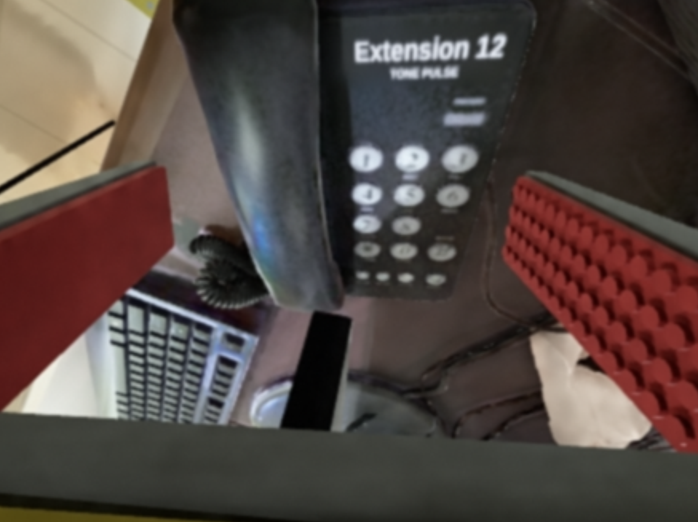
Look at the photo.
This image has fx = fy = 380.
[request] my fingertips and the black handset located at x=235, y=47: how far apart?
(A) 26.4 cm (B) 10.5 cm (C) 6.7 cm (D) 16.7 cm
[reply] (C)
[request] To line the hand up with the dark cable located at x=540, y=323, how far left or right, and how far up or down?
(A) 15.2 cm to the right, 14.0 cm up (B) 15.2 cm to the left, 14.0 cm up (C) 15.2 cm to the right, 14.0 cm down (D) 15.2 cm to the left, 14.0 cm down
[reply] (C)
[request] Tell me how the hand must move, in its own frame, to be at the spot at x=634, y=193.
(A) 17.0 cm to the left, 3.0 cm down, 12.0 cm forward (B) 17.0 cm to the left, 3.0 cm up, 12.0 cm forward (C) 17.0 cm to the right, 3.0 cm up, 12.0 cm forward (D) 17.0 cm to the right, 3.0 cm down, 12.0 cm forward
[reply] (D)
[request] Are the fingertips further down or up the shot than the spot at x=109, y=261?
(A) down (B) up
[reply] (B)
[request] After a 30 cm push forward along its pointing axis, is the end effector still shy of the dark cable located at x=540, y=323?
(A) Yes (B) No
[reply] (B)
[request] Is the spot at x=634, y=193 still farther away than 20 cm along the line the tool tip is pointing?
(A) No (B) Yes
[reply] (A)
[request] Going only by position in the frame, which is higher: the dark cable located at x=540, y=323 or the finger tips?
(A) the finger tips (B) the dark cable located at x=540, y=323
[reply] (A)
